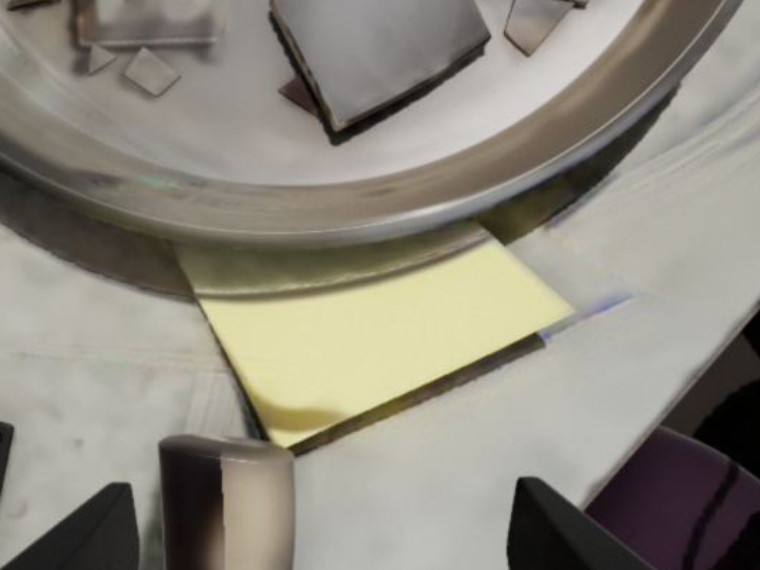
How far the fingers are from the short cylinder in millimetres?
Approx. 72 millimetres.
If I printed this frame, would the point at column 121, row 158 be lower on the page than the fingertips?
No.
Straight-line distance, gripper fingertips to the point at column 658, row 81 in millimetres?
Approx. 128 millimetres.
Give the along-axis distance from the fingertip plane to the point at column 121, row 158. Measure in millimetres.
Approx. 108 millimetres.
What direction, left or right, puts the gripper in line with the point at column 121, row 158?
Left.
